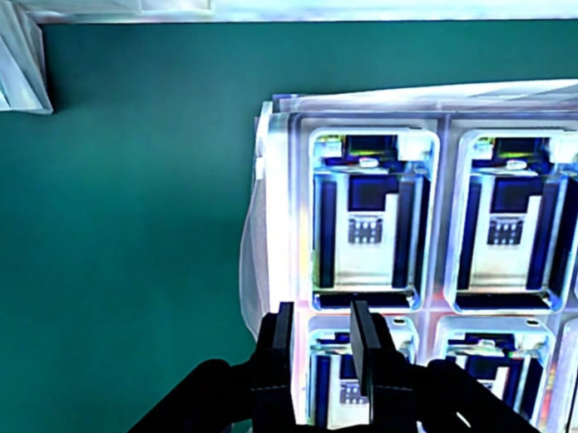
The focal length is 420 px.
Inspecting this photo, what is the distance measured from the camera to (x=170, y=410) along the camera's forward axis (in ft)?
0.428

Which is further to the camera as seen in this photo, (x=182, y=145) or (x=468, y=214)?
(x=182, y=145)

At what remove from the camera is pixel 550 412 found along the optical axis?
0.958ft

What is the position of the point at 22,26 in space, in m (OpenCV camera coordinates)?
(-0.148, -0.106, 0.239)

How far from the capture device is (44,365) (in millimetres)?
324

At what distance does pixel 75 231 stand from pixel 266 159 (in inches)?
5.65

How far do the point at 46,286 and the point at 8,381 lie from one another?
0.292 feet

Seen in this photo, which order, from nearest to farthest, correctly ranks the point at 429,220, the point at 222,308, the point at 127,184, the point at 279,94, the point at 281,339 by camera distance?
the point at 281,339, the point at 429,220, the point at 279,94, the point at 127,184, the point at 222,308

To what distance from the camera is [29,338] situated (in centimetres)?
31.6

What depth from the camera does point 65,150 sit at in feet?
0.888

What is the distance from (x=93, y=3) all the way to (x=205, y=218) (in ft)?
0.444

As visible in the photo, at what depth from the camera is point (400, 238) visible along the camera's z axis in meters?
0.253

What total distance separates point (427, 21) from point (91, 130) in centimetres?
21.3

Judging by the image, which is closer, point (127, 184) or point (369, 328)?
point (369, 328)

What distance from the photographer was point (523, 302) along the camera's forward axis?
256 millimetres

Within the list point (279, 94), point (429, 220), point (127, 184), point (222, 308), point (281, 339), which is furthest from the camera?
point (222, 308)

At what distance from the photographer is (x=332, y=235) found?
0.253 metres

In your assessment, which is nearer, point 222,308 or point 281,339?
point 281,339

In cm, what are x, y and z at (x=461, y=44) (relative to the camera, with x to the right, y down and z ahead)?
(10.2, -10.1, 24.4)

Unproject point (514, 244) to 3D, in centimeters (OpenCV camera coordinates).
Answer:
(13.7, 1.7, 25.3)

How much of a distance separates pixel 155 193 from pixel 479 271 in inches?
8.31

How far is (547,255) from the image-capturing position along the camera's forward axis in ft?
0.833

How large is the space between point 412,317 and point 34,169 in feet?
0.850
